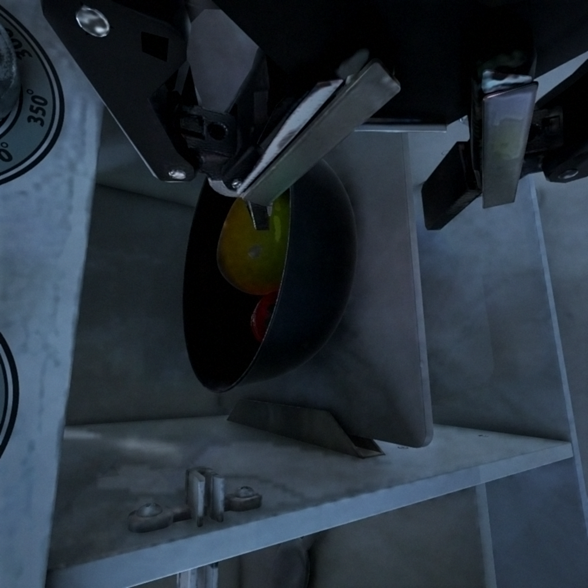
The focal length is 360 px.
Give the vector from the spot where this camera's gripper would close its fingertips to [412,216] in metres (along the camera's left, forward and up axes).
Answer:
(-0.041, 0.023, 0.005)

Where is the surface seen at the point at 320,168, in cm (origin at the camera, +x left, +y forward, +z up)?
(-1.4, 19.0, 6.7)

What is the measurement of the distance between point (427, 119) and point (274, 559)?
14.37 inches

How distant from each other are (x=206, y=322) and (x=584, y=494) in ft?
0.948

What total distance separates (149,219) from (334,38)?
0.359m

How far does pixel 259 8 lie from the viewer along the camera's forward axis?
0.065 meters

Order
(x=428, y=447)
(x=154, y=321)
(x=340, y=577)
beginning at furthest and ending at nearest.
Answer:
(x=154, y=321)
(x=340, y=577)
(x=428, y=447)

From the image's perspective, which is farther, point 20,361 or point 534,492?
point 534,492

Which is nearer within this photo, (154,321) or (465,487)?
(465,487)

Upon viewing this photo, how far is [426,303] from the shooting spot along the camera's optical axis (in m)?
0.344

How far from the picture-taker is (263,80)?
95mm

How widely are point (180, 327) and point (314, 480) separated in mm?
267

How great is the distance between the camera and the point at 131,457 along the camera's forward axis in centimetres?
19.7

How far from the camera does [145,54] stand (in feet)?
0.223

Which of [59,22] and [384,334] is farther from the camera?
[384,334]

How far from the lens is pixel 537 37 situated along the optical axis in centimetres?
6.8

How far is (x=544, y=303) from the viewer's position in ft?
0.848

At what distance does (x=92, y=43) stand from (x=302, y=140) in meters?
0.044

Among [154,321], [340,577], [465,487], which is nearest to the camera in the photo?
[465,487]

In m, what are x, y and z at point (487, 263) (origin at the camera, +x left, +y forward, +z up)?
(-0.161, 0.298, 0.025)

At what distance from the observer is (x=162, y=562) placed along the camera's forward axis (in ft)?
0.319

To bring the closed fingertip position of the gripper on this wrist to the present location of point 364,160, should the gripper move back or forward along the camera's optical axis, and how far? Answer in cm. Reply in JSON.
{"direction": "forward", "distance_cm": 5.7}

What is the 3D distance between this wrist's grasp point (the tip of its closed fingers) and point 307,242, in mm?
22

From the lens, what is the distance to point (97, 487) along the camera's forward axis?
146 millimetres

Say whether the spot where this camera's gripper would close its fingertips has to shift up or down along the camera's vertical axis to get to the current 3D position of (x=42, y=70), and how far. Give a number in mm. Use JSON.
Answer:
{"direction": "up", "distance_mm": 22}

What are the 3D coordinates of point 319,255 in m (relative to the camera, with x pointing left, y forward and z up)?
(-0.012, 0.172, 0.018)
